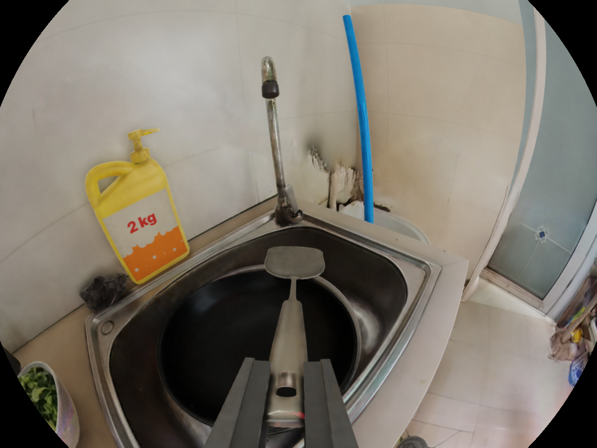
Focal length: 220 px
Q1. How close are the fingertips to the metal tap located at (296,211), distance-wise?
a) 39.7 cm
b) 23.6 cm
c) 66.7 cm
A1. a

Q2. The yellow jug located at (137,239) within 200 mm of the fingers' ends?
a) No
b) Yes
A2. a

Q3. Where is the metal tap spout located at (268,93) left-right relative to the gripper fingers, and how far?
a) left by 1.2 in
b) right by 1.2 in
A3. a

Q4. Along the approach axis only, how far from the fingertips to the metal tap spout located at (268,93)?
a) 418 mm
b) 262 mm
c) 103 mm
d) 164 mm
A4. d

